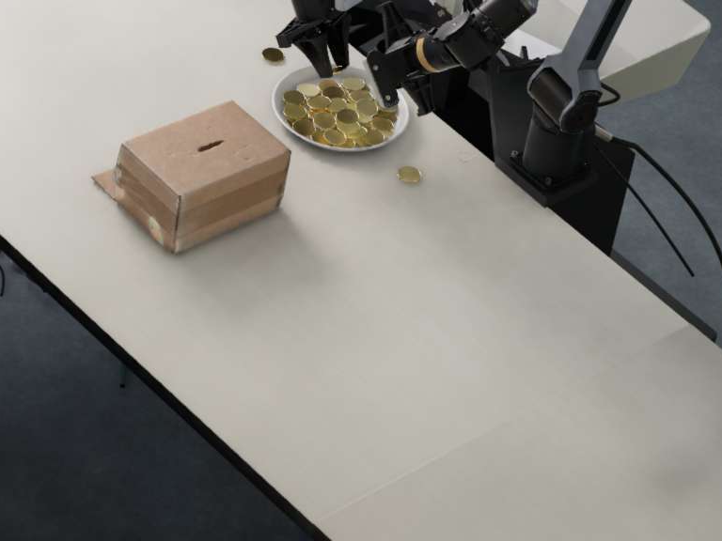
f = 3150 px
Please tell me the depth of the brown cardboard box at [176, 168] as seen from the camera. Reply in plain English.
I'd say 4.25 m.
Give me the depth of the light grey plate at [404, 108]. Reply in plain English.
Roughly 4.57 m from the viewpoint.
What's the camera depth reading for the spot at [541, 430]? Reply in plain English.
About 4.11 m.
Judging from the image, how far is the brown cardboard box at [176, 168] from the light grey plate at [404, 108]? Reply in plain English.
Somewhere around 0.45 m.
